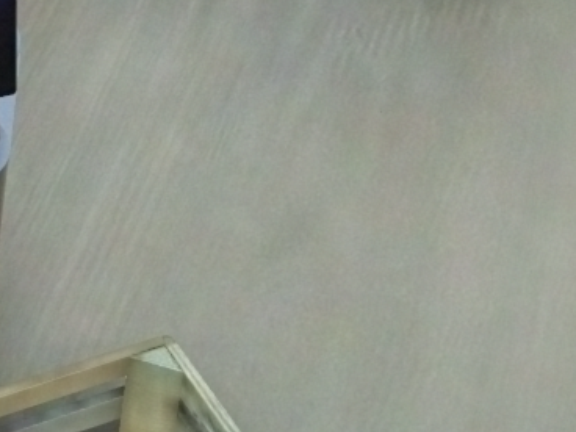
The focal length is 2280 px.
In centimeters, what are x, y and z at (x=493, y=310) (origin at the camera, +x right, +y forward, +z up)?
(8.8, 97.5, -4.0)

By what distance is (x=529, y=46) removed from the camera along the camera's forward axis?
44.17 inches

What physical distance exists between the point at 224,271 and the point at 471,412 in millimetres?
124

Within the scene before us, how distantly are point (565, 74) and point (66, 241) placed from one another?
278mm

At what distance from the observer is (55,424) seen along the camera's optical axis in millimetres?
846

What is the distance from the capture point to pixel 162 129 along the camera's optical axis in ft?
3.41

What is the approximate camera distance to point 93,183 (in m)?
1.00

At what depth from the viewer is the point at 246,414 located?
91.1 cm

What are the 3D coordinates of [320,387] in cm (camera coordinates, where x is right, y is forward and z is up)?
(1.3, 92.7, -6.9)

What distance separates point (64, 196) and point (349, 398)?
0.16 metres

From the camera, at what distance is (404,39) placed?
1.11m

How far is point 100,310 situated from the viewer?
944 millimetres

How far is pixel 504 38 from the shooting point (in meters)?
1.12

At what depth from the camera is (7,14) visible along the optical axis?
721 millimetres

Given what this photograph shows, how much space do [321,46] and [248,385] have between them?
0.772ft

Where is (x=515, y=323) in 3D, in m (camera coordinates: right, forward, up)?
(0.096, 0.970, -0.045)
